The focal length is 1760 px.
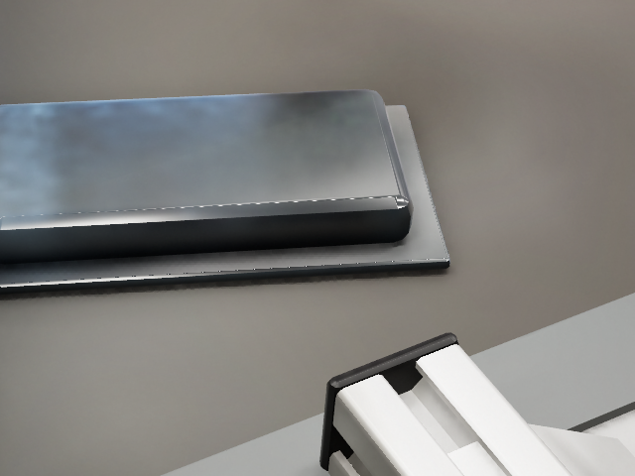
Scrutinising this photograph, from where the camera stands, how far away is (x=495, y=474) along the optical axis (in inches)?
13.37

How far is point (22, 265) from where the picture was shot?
1.319ft

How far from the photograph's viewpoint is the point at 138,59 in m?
0.47

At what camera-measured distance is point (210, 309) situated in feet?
1.31

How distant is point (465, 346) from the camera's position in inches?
15.59

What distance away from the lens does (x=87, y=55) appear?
0.47 m

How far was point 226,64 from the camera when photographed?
0.47 meters

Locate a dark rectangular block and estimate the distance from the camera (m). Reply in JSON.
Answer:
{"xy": [90, 229], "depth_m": 0.398}

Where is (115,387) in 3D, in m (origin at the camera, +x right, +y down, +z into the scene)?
(-0.044, 0.032, 0.381)

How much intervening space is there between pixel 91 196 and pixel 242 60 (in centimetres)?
8.4

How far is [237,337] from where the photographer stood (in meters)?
0.39

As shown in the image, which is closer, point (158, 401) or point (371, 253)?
point (158, 401)

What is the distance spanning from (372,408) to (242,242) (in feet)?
0.24

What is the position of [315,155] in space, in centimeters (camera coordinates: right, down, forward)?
(-0.1, -2.0, 41.8)

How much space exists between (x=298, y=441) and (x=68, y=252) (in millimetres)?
72

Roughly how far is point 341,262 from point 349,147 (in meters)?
0.03

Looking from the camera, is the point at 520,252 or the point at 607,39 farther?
the point at 607,39

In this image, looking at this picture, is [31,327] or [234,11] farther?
[234,11]
